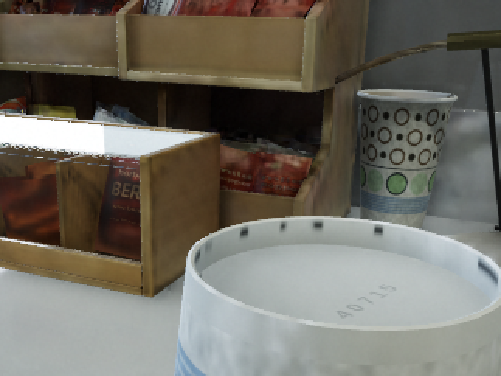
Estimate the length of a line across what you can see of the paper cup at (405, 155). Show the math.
True size ~ 7.1 cm
Edges: (359, 148), (438, 161)
Size in the image = sqrt((438 - 359)**2 + (161 - 148)**2) = 80 px
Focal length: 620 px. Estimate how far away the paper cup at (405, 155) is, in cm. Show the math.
Depth = focal length * true size / size in the image = 620 * 7.1 / 80 = 55.0 cm
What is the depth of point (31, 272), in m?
0.457
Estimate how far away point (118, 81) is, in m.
0.719
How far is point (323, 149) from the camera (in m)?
0.520
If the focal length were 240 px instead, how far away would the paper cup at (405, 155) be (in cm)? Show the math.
Depth = focal length * true size / size in the image = 240 * 7.1 / 80 = 21.3 cm
